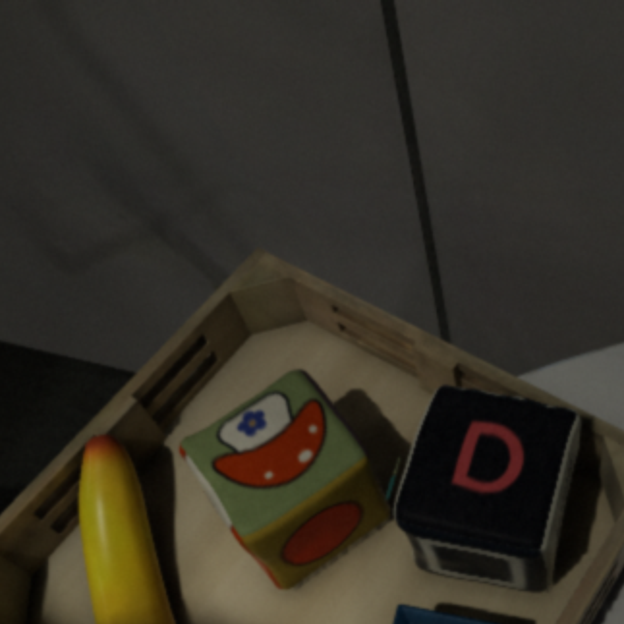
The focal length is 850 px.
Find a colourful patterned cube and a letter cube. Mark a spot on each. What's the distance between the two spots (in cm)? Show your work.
Colourful patterned cube: pixel (292, 497), depth: about 43.3 cm
Letter cube: pixel (509, 512), depth: about 41.5 cm
Difference across the image: about 10.9 cm
Depth difference = 43.3 - 41.5 = 1.8 cm
Straight-line distance = sqrt(difference across the image^2 + depth difference^2) = sqrt(10.9^2 + 1.8^2) = 11.0 cm
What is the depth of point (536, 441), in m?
0.43
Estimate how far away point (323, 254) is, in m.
1.02
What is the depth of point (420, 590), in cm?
48.1
